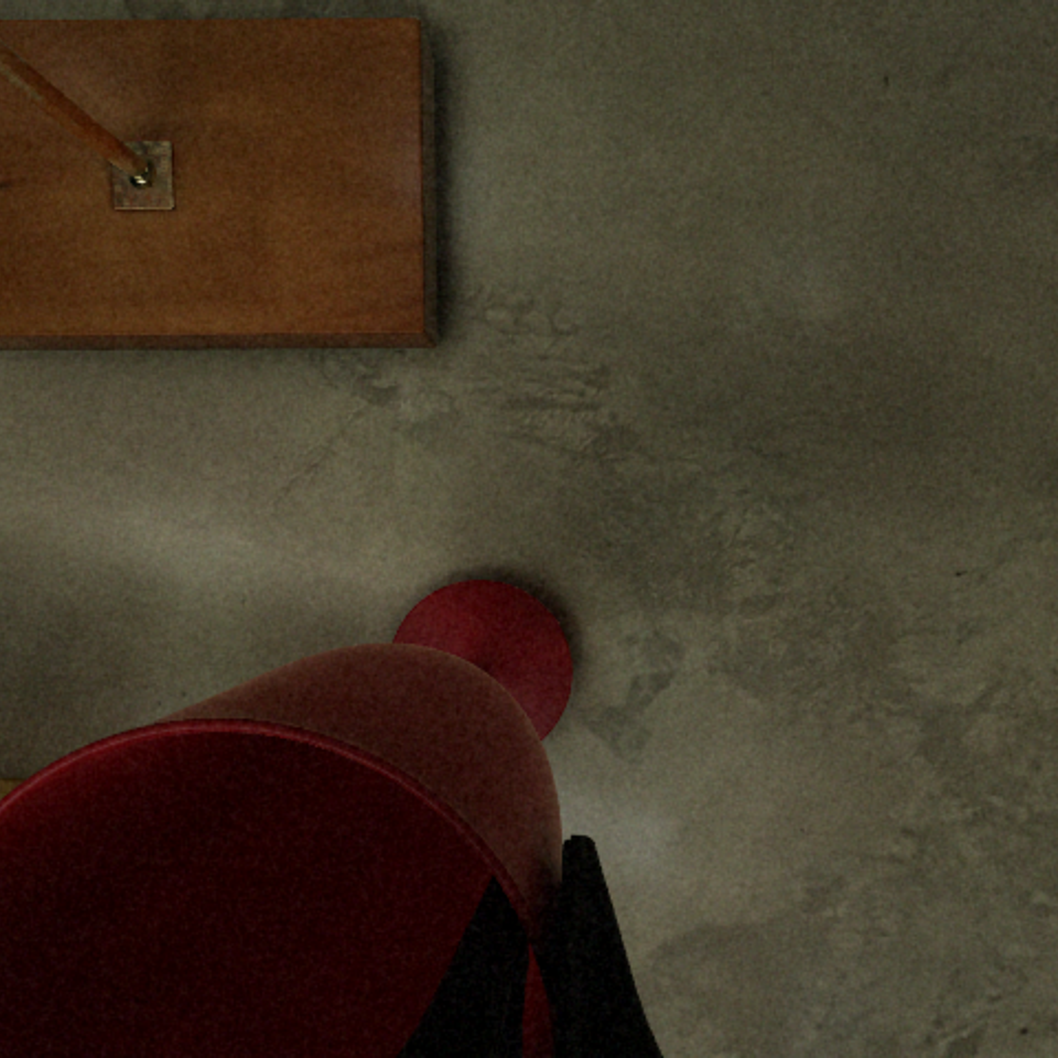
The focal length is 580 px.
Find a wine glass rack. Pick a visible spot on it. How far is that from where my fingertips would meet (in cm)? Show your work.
Where the fingertips would meet: pixel (549, 872), depth ≈ 9.2 cm
Wine glass rack: pixel (192, 159), depth ≈ 22.0 cm
Forward = object depth - fingertip depth = 22.0 - 9.2 = 12.8 cm
Right of the fingertips ≈ -14.2 cm
Down from the fingertips ≈ -19.6 cm
Total distance = sqrt(forward^2 + right^2 + down^2) = sqrt(12.8^2 + (-14.2)^2 + (-19.6)^2) = 27.4 cm
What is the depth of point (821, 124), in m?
0.243
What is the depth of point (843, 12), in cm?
24.2
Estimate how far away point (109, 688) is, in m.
0.246
